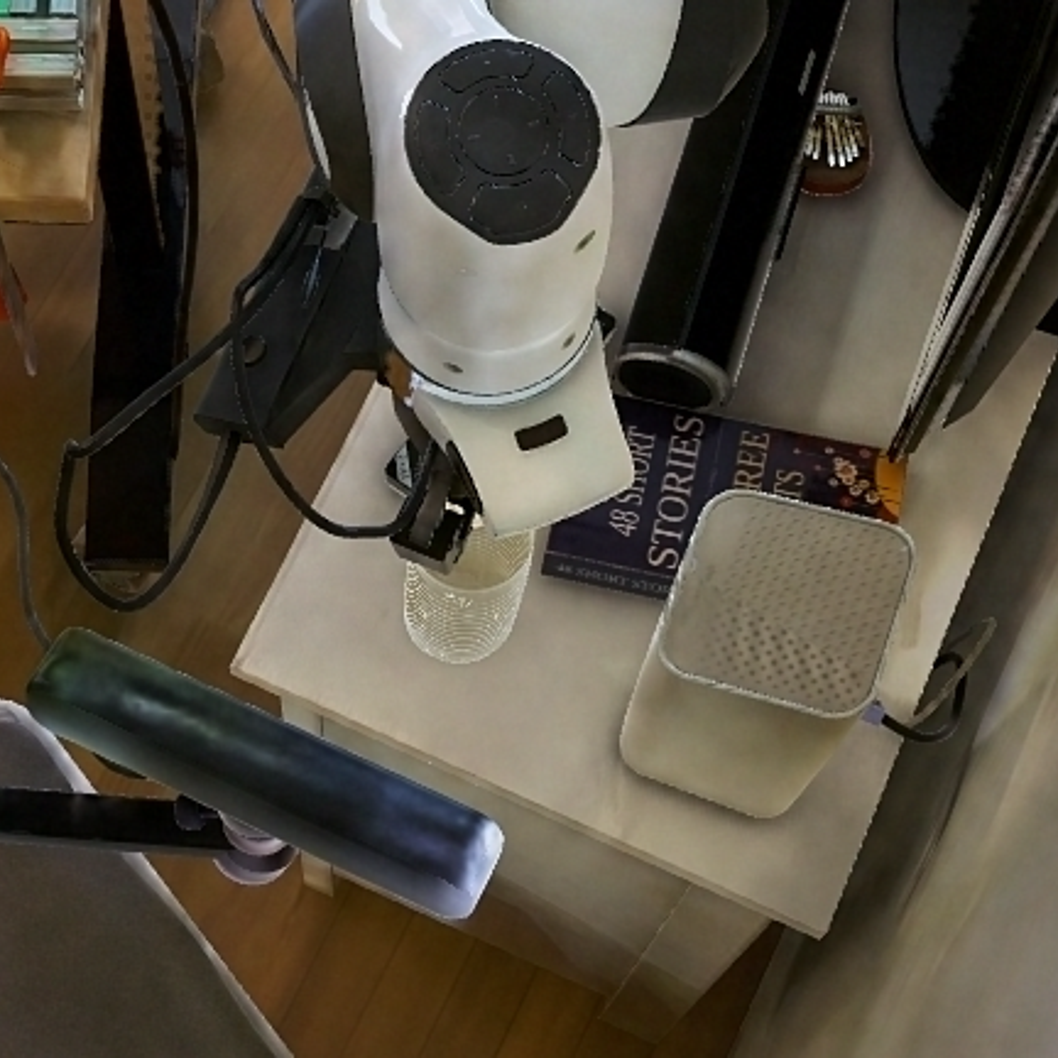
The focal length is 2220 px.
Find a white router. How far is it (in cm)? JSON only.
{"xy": [804, 608], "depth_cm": 104.8}
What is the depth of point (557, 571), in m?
1.261
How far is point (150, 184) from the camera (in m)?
1.717
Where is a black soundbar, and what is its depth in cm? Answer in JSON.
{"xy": [757, 170], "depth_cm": 126.3}
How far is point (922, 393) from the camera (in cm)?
115.9
